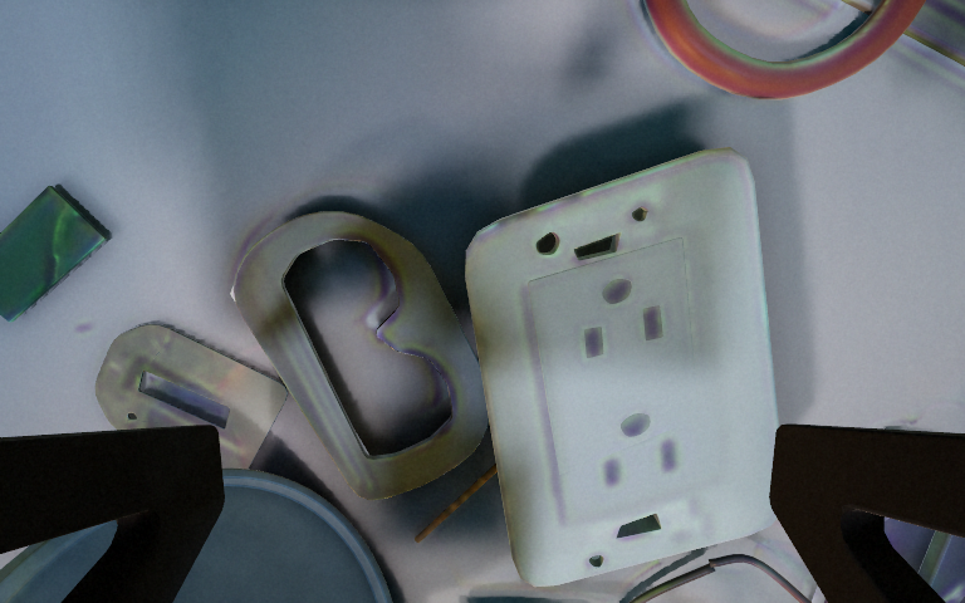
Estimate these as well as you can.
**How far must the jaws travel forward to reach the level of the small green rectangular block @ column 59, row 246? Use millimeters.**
74 mm

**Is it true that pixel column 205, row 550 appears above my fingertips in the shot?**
no

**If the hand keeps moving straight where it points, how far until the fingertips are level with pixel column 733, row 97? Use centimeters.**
7.7 cm

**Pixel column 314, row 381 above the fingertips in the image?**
yes

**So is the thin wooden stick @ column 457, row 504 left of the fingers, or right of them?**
left

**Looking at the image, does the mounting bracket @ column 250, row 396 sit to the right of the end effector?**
no

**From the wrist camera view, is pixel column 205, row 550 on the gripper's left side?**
yes

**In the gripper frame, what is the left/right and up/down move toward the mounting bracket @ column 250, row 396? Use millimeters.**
left: 79 mm, down: 17 mm

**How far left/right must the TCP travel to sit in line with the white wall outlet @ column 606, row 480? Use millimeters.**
right: 33 mm

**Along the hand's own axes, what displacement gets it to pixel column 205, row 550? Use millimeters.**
left: 75 mm, down: 46 mm, forward: 39 mm

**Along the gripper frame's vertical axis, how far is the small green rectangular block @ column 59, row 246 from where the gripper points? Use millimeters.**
up: 32 mm

